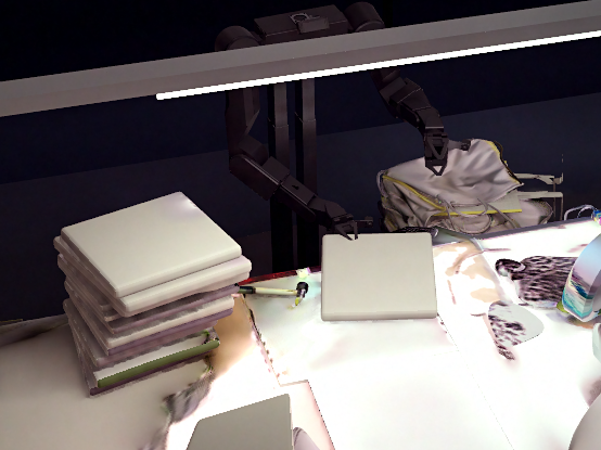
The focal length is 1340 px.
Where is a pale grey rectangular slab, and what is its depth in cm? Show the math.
Position in the image: (394, 272)
Opposite edges: (321, 278), (434, 275)
Size in the image = sqrt((434 - 321)^2 + (278 - 275)^2) = 113 px
Real size ≈ 32.8 cm
Depth = focal length * real size / size in the image = 1340 * 32.8 / 113 = 389.0 cm
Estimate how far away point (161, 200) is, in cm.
372.6
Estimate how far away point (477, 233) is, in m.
4.30
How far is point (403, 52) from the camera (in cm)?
299.7
